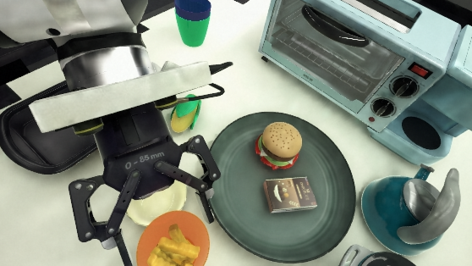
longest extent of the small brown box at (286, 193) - 3.0 inches
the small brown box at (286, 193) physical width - 2.0 inches
